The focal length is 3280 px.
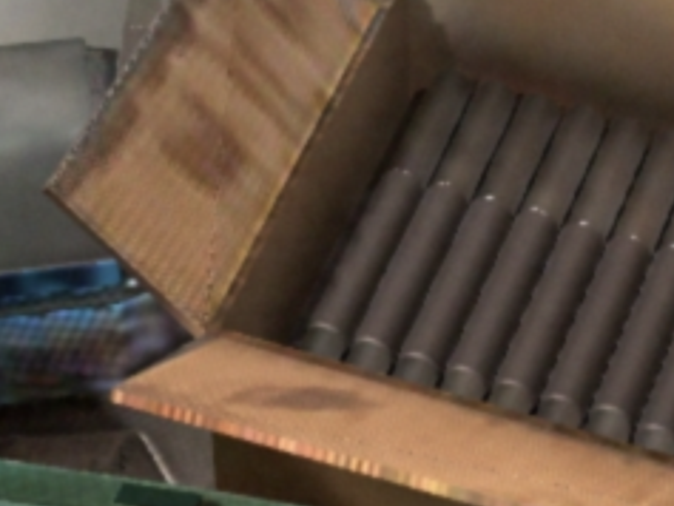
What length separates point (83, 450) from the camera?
0.942m

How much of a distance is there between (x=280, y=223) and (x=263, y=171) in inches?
0.57

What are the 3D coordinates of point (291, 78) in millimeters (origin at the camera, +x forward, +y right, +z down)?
(891, -12, -48)

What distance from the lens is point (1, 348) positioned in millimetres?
958

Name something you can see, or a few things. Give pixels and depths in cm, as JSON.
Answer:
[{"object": "rod", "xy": [459, 268], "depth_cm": 89.0}]

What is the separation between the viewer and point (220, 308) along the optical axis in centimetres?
84.8

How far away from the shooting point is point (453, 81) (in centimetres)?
94.0

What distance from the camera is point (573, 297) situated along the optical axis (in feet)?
2.905

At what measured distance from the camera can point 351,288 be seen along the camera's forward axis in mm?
886

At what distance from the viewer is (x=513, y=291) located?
885 millimetres

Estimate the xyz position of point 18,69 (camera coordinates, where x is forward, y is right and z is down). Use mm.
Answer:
(1007, -98, -56)

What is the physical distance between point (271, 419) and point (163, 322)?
0.195 meters

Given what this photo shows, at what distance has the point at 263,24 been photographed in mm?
888
